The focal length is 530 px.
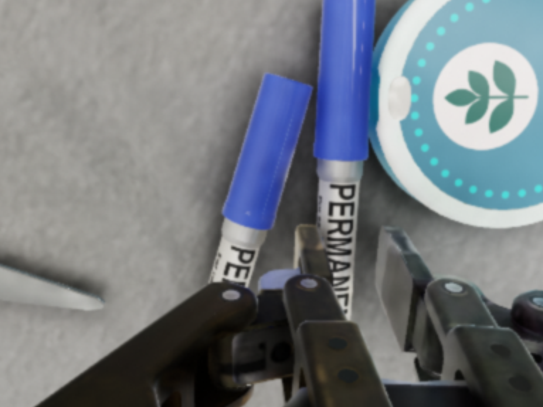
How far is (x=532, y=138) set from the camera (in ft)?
0.503

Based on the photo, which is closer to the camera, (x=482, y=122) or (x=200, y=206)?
(x=482, y=122)

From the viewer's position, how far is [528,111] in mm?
152

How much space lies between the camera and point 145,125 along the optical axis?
6.68 inches

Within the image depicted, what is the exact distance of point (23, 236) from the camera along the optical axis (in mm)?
178

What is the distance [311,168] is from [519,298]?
0.077 metres

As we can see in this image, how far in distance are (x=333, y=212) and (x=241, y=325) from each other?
0.061 m

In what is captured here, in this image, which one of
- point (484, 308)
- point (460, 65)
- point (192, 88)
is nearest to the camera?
point (484, 308)

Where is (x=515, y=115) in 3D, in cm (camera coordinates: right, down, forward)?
(7.0, -2.5, 15.2)

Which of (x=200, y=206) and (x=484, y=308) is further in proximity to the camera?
(x=200, y=206)

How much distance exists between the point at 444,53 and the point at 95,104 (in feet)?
0.354

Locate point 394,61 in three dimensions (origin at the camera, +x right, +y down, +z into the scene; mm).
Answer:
(35, -40, 147)

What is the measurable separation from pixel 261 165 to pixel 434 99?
5.3cm

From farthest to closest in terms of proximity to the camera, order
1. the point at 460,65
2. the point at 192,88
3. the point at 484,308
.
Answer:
the point at 192,88
the point at 460,65
the point at 484,308

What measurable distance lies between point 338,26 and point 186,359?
0.331 feet

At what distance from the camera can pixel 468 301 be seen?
11.9 centimetres

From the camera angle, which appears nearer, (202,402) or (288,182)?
(202,402)

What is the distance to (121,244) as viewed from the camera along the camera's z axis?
0.179 meters

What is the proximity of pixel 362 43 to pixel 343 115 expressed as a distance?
0.069 feet

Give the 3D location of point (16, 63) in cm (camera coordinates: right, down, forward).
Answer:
(-8.1, -4.5, 16.6)

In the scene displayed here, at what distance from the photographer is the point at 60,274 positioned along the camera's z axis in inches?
7.12

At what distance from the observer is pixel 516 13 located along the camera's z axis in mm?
146

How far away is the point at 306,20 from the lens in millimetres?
165
